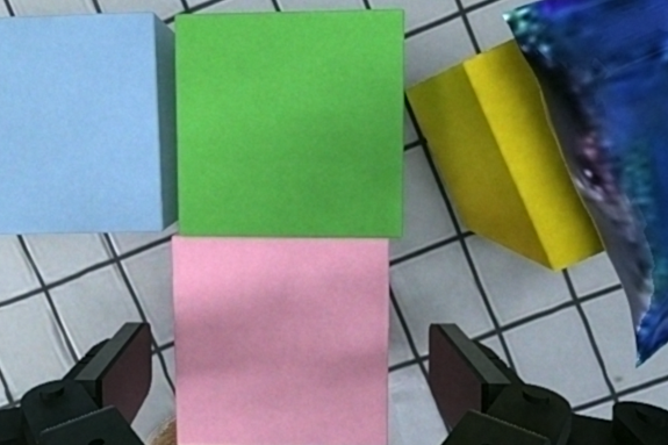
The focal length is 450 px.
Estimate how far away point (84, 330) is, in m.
0.219
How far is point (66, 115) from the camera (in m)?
0.143
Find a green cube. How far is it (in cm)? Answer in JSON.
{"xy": [317, 145], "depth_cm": 13.9}
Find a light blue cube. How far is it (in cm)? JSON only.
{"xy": [51, 153], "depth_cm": 14.4}
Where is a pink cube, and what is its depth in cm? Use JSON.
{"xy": [296, 311], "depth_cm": 14.3}
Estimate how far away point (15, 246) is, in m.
0.216
